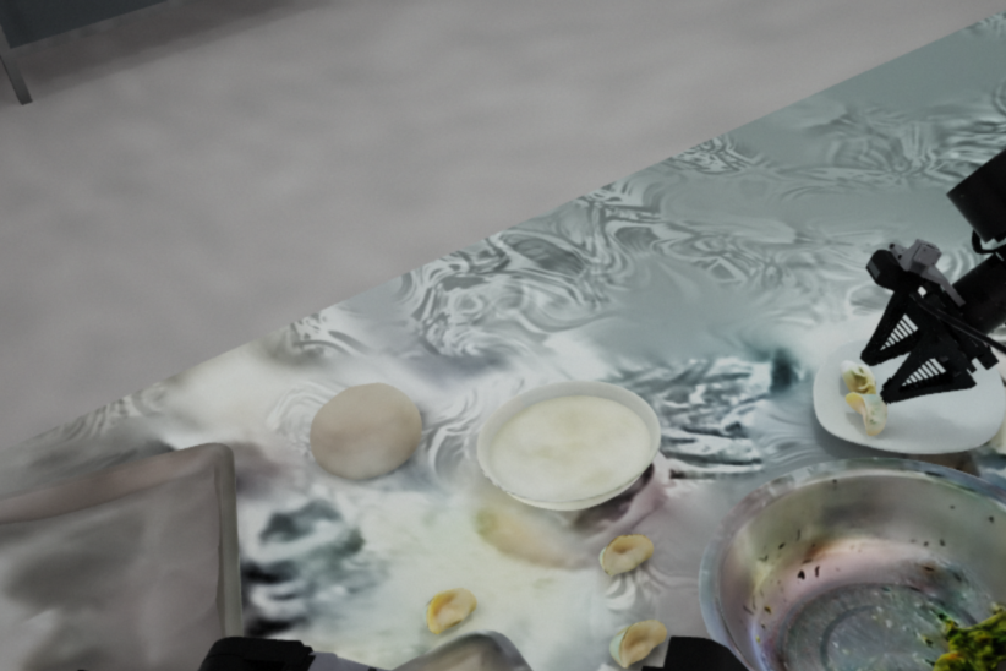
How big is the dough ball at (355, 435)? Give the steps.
Physical size ≈ 11.8 cm
Opposite edges: (314, 456), (415, 406)
Size in the image = √((415 − 314)² + (456 − 406)²) = 113 px
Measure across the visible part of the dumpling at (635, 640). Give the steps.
Physical size ≈ 5.0 cm
Opposite edges: (613, 658), (660, 622)
Size in the image = √((660 − 613)² + (658 − 622)²) = 59 px
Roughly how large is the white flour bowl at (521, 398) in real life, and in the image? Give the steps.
Physical size ≈ 18.1 cm
Opposite edges: (476, 445), (659, 445)
Size in the image = 659 − 476 = 183 px
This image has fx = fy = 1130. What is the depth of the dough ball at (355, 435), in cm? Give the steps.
Depth = focal length × physical size / size in the image = 1130 × 11.8 / 113 = 118.0 cm
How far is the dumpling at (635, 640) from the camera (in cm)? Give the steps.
Depth = focal length × physical size / size in the image = 1130 × 5.0 / 59 = 95.8 cm
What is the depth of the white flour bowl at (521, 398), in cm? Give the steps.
Depth = focal length × physical size / size in the image = 1130 × 18.1 / 183 = 111.8 cm
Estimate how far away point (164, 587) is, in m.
1.068
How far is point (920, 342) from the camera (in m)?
1.017
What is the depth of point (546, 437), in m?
1.126
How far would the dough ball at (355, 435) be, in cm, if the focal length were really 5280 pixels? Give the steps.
Depth = focal length × physical size / size in the image = 5280 × 11.8 / 113 = 551.4 cm
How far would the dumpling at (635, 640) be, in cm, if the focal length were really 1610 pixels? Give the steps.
Depth = focal length × physical size / size in the image = 1610 × 5.0 / 59 = 136.4 cm
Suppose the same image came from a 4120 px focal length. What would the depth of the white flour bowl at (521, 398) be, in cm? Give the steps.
Depth = focal length × physical size / size in the image = 4120 × 18.1 / 183 = 407.5 cm
